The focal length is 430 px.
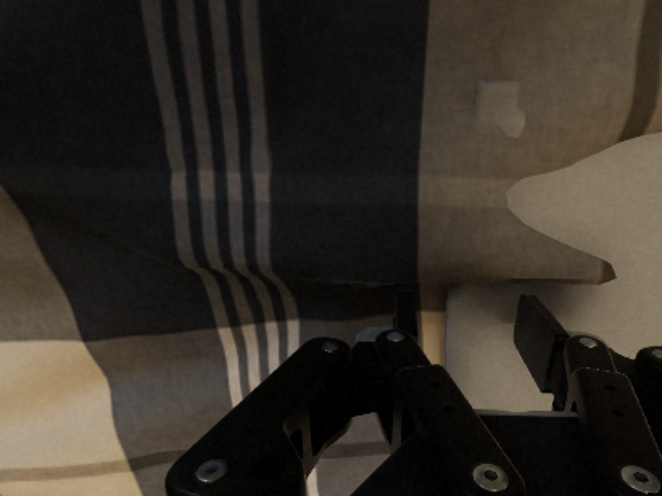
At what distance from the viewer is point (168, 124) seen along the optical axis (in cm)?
18.2

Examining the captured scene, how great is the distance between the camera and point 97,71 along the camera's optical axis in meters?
0.180

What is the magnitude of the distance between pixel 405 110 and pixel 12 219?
164mm

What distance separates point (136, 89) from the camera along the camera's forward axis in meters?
0.179

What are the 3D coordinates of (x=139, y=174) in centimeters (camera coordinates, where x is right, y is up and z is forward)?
(-7.3, 2.8, 18.7)

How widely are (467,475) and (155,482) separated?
0.767ft

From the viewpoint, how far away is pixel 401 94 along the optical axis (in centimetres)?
16.9

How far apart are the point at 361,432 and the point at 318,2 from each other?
19.3cm

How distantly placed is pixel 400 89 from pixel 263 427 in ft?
0.438

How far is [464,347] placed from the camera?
0.181 meters

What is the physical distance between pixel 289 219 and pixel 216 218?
0.029 meters

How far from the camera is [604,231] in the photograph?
0.155m

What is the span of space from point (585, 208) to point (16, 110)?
8.44 inches

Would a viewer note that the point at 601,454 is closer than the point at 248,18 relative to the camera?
Yes

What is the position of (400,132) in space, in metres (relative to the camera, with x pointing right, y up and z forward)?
(0.029, 0.044, 0.170)

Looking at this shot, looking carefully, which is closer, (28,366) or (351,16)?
(351,16)

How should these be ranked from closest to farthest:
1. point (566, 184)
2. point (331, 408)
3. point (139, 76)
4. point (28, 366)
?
1. point (331, 408)
2. point (566, 184)
3. point (139, 76)
4. point (28, 366)

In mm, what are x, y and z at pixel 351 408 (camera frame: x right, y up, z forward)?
(6, -45, 116)

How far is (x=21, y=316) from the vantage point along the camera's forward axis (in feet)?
0.718

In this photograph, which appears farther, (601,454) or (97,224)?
(97,224)

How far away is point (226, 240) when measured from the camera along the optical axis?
7.37 inches

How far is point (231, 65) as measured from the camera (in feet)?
0.568

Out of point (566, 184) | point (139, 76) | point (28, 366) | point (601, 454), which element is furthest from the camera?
point (28, 366)
